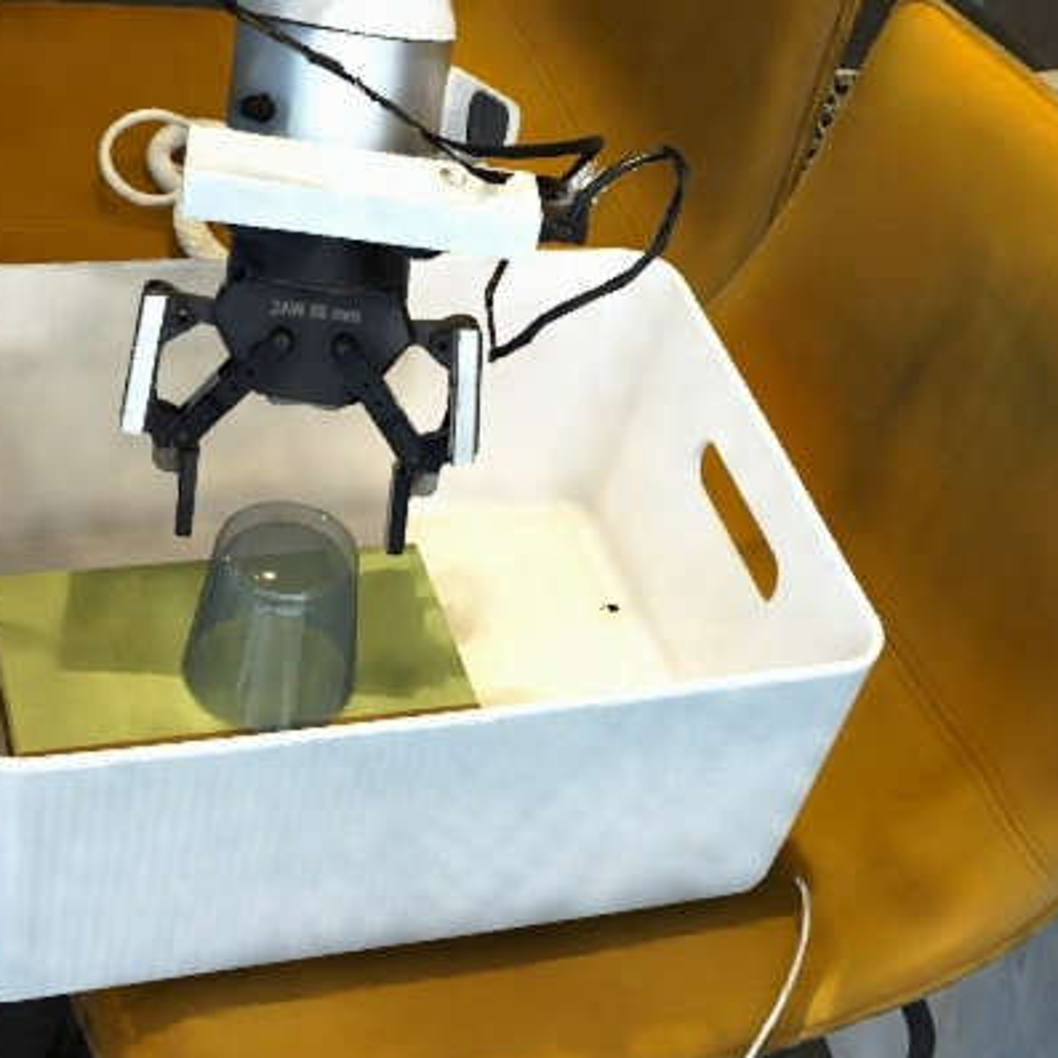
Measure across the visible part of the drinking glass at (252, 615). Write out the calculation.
Physical size ≈ 6.9 cm
Endpoints: (195, 614), (356, 619)
Apparent size = √((356 - 195)² + (619 - 614)²) = 161 px
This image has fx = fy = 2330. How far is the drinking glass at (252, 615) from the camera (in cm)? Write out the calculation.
Distance from the camera = focal length × physical size / apparent size = 2330 × 6.9 / 161 = 99.9 cm
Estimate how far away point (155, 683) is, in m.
1.020
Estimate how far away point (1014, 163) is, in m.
1.089
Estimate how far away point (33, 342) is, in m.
1.046
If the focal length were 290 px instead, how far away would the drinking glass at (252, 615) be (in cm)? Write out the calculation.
Distance from the camera = focal length × physical size / apparent size = 290 × 6.9 / 161 = 12.4 cm
